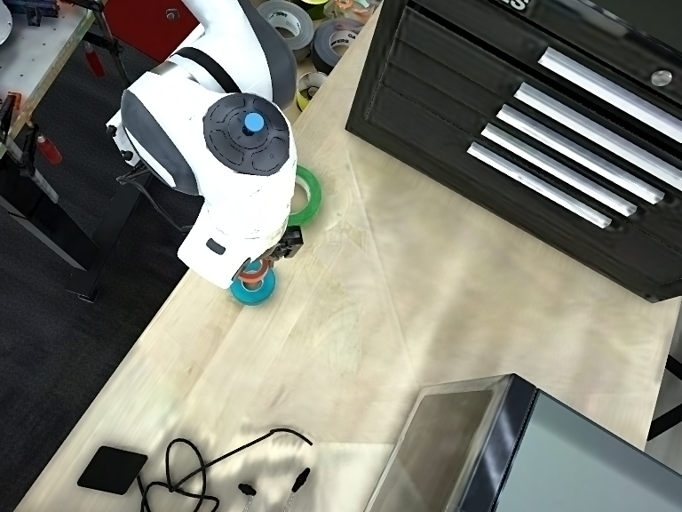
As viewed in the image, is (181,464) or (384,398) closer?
(181,464)

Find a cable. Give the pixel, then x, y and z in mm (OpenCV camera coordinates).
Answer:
[273,431], at (-101, 260, 684)

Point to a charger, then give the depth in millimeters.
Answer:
(114, 470), 633 millimeters

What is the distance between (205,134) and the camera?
0.359 meters

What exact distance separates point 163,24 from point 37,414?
154.9 cm

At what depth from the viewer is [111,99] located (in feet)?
5.863

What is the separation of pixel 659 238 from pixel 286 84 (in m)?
0.624

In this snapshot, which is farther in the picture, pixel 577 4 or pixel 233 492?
pixel 233 492

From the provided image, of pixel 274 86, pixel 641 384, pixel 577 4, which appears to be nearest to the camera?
pixel 274 86

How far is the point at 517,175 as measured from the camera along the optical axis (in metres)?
0.738

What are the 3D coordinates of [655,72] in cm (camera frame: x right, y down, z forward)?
(34.9, -20.3, 51.1)

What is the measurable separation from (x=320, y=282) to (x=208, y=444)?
298 millimetres

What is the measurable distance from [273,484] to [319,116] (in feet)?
2.090

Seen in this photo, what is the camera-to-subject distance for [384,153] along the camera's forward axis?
88.0cm

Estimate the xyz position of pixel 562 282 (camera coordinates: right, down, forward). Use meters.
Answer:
(0.411, 0.049, 0.856)

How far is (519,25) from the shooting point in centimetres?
54.1

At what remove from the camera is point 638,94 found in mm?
542

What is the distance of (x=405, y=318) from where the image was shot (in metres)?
0.783

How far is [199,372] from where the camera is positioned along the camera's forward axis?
0.702 meters
